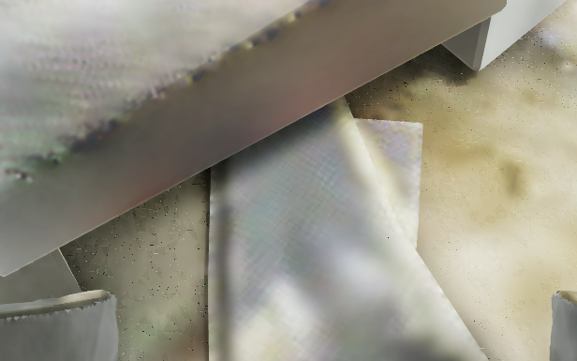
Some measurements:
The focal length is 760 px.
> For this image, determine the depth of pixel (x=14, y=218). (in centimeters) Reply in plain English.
The camera is 8.7 cm from pixel (x=14, y=218).
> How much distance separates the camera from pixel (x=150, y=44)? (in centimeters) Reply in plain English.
8.5 cm from the camera.
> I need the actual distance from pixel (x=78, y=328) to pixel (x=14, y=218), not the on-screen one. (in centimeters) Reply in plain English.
My estimate is 1.6 cm.
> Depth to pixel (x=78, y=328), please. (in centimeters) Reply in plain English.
The depth is 7.8 cm.
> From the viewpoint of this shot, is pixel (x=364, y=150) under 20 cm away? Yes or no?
Yes.
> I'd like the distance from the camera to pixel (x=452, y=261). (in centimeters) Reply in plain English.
Close to 11.6 cm.
